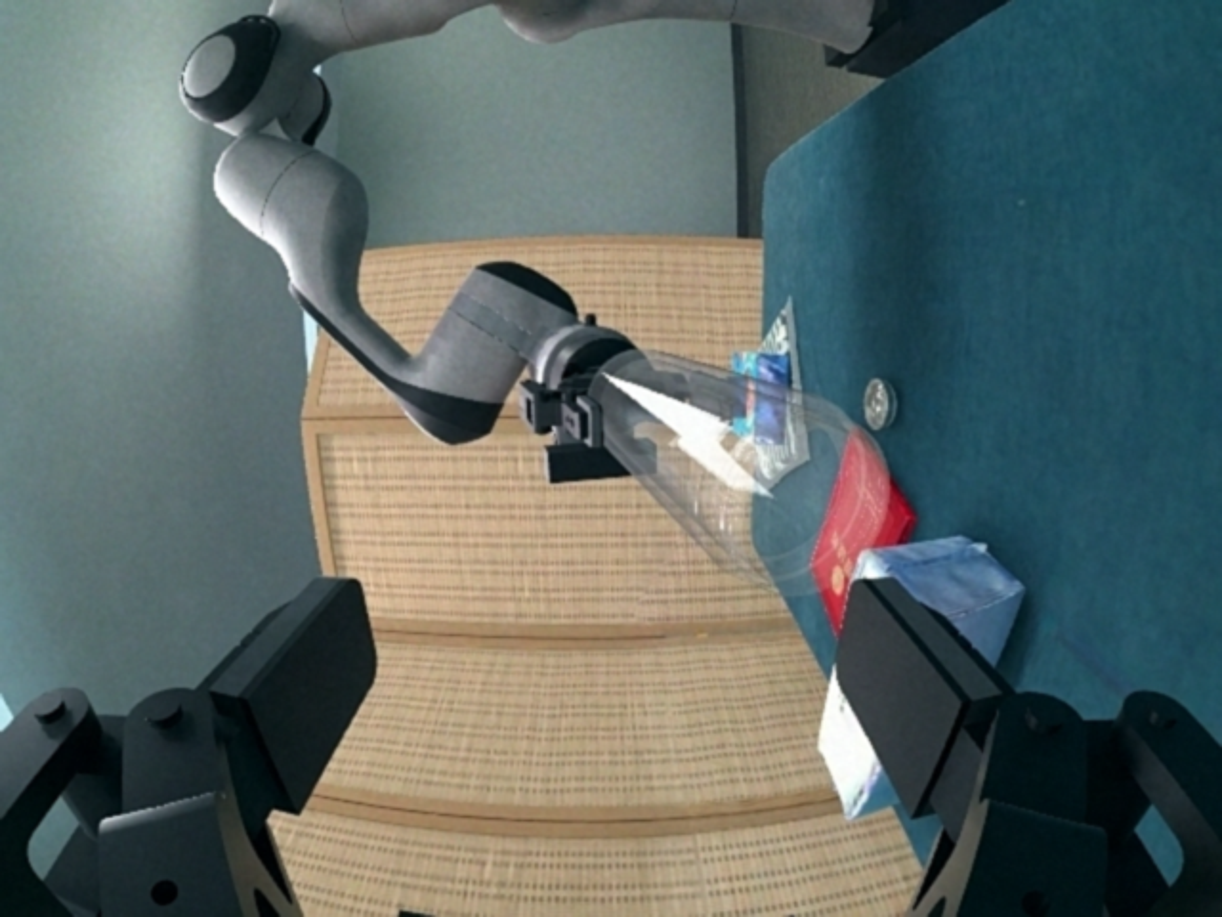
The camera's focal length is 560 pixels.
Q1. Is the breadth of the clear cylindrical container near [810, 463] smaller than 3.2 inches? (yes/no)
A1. yes

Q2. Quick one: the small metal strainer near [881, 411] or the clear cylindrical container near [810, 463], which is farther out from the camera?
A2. the small metal strainer

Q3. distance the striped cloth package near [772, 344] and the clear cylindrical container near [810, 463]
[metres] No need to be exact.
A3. about 0.69 metres

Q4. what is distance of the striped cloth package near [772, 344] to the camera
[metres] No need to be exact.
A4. about 0.86 metres

